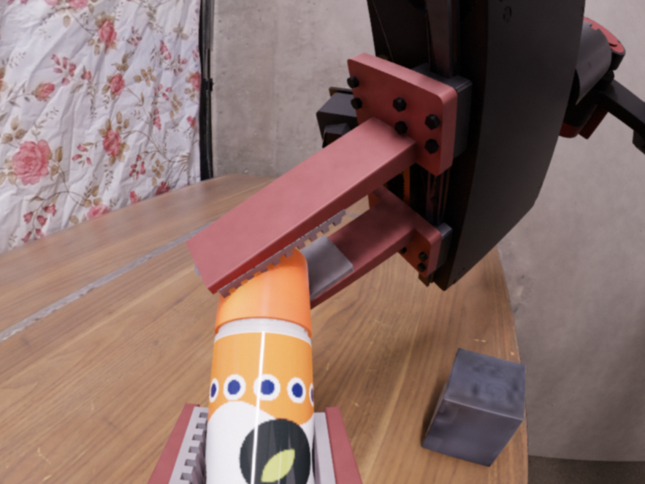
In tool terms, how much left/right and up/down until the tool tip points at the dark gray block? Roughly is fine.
Right by 5 inches, then down by 3 inches
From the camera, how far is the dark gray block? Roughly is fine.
Around 6 inches
